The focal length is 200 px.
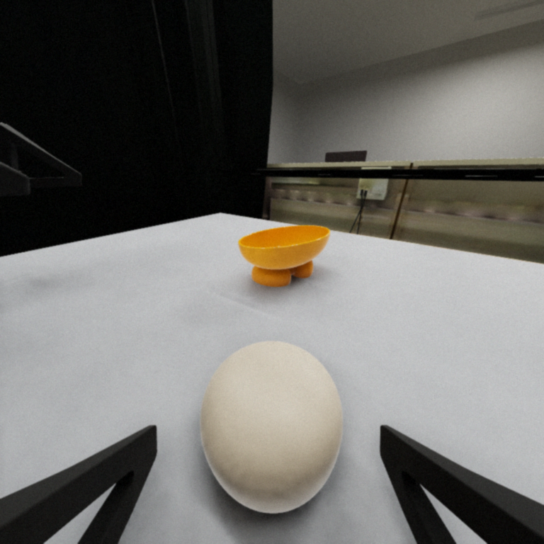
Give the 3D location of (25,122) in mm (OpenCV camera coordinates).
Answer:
(-1013, -614, 817)

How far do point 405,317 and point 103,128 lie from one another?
1476 mm

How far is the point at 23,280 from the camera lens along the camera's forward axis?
0.860 ft

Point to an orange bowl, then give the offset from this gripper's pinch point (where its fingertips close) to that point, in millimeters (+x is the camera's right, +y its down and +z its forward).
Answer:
(268, 253), offset (-2, -94, 118)

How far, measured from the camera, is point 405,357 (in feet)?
0.49

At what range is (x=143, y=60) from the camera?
42.92 inches

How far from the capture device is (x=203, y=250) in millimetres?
356

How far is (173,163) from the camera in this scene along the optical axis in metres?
1.35

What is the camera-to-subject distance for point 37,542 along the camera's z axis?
0.04m

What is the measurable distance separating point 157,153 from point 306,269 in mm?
1446

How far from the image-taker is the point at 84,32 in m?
0.89

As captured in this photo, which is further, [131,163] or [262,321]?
[131,163]

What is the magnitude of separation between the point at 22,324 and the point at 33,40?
4.361 feet

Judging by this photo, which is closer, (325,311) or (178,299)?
(325,311)

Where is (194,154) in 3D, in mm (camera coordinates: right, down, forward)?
(-578, -879, 1478)

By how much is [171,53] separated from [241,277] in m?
1.75

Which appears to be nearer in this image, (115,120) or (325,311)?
(325,311)

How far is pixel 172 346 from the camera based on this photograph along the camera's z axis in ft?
0.53
